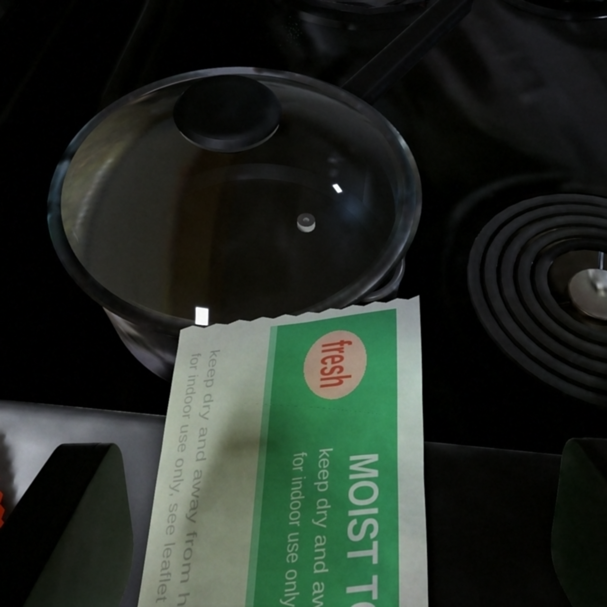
Which way should I jog the tool to line it up with the cookware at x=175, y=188, left or right?
=> left
Report the horizontal and vertical correction that brings the gripper in line with the pot at x=423, y=26. Report lengths in centimetres.
=> 8.2 centimetres right, then 10.2 centimetres up
For this frame, decide whether the end effector is aligned with the spot at pixel x=211, y=442 to within 5 centimetres.
=> yes
How far does the arm still need to advance before the fingertips are even with the spot at pixel x=91, y=291 (centimetres)?
=> 20.1 centimetres
